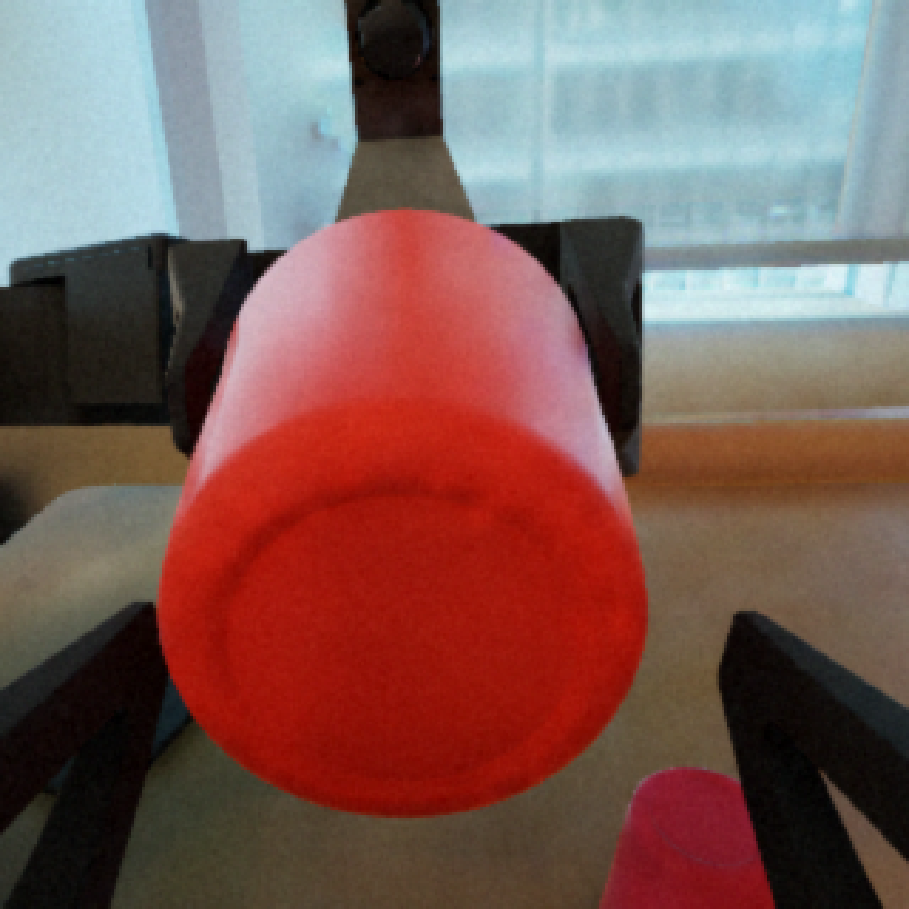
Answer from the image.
### gripper aperture needed for the orange-red plastic cup near 487,572?
5.0 cm.

### From where this photo was taken, how far away is the orange-red plastic cup near 487,572?
7.4 cm.

